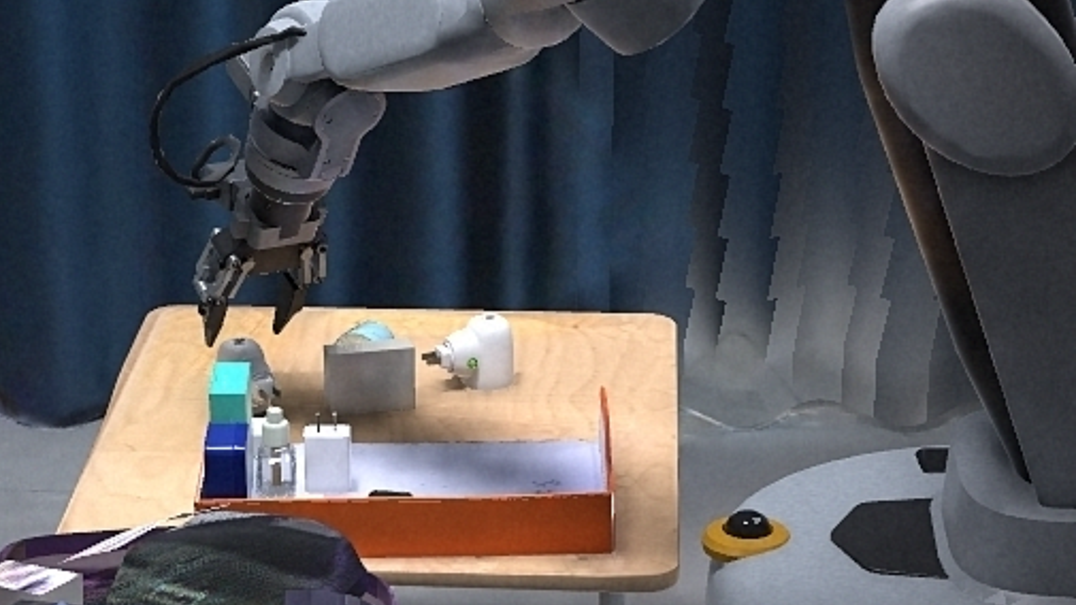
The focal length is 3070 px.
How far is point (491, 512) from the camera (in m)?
2.22
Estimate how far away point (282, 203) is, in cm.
235.7
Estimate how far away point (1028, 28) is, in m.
2.16
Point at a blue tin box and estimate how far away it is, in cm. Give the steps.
Location: (237, 467)
Endpoints: (227, 423), (227, 498)
Size in the image = 498 - 423 = 75 px
True size ≈ 5.7 cm
Depth = focal length · true size / size in the image = 3070 · 5.7 / 75 = 233.3 cm
